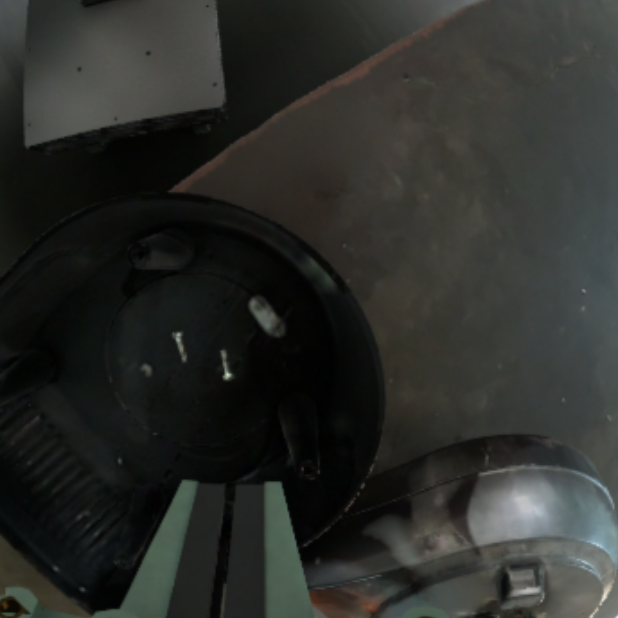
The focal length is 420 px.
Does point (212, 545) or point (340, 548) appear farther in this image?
point (340, 548)

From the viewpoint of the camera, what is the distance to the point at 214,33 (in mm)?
836

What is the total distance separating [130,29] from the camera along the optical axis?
0.81 m

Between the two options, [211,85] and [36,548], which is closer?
[36,548]

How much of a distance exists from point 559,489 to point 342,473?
0.09 m

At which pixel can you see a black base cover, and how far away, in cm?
[65, 480], 16.9 cm

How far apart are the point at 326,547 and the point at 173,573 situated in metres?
0.11

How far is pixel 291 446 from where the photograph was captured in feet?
0.52

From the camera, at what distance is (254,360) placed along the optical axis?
19.0cm

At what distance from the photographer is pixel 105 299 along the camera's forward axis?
0.587ft

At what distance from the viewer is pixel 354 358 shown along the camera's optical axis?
6.37 inches

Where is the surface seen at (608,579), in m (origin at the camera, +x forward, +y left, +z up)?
(0.126, -0.138, -0.119)

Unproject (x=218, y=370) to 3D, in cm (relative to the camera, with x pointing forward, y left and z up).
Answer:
(18.9, 4.2, -2.9)

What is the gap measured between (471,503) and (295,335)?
0.11 meters

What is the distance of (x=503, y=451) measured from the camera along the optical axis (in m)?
0.16

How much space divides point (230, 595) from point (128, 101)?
3.416ft

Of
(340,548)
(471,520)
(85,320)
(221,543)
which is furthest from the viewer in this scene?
(85,320)

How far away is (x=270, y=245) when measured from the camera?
177 mm
